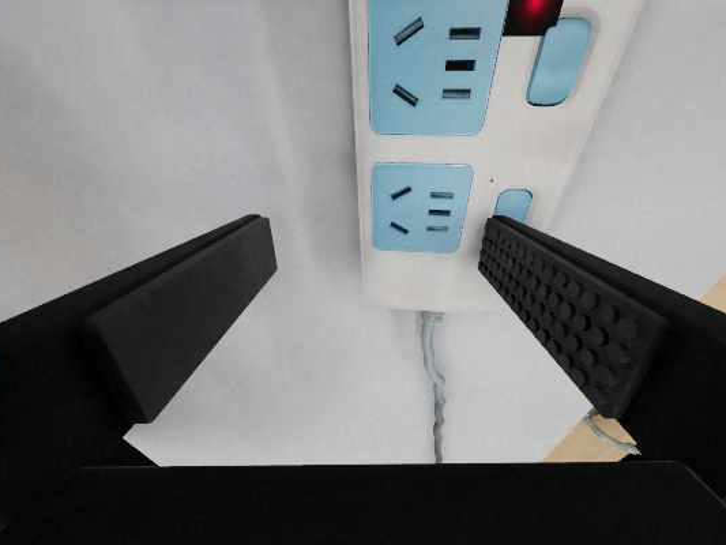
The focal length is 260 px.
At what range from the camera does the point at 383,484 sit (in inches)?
0.71

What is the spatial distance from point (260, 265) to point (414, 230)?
5.5 centimetres

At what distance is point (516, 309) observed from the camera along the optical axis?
0.225ft

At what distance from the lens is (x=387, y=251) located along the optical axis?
0.348ft

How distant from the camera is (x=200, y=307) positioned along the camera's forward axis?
0.193 feet

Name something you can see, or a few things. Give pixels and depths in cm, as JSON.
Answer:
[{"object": "cord", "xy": [590, 423], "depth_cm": 22.5}]

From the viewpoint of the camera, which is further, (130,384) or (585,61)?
(585,61)

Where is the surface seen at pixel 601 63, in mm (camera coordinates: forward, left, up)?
(63, -62, 54)

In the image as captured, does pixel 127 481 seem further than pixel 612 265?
No

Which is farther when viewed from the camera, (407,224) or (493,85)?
(407,224)

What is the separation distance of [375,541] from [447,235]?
93 millimetres

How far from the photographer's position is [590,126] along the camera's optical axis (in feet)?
0.23

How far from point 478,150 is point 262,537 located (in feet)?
0.31

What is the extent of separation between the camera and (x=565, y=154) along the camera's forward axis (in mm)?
76

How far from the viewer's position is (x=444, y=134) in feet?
0.26

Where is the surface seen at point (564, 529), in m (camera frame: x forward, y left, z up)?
(0.015, -0.012, -0.015)

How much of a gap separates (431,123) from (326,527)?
8.9 centimetres

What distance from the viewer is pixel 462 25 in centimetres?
6.4
